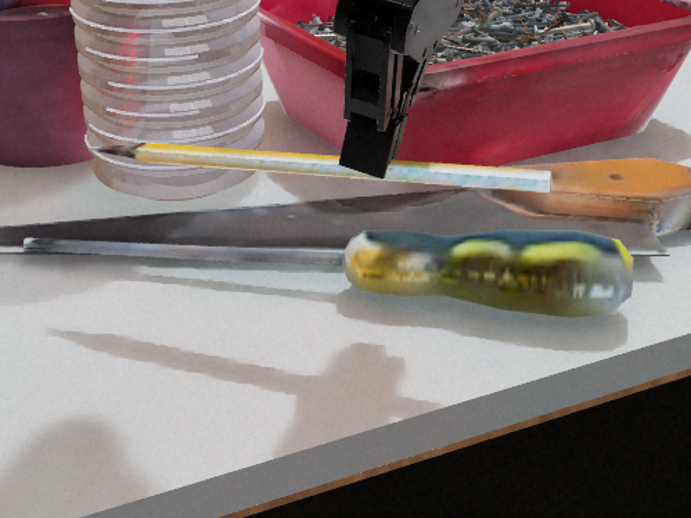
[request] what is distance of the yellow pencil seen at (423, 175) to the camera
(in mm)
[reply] Depth: 430 mm.
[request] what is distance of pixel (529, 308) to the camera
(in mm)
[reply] Depth: 479 mm.
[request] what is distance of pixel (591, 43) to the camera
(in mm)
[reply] Depth: 578 mm.
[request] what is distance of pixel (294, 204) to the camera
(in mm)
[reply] Depth: 559 mm.
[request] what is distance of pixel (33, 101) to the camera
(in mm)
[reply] Depth: 590 mm.
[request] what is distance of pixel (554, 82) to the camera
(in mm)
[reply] Depth: 587 mm.
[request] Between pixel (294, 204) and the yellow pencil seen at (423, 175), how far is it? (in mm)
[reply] It's about 140 mm.
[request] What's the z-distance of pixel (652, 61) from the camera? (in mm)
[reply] About 609 mm.
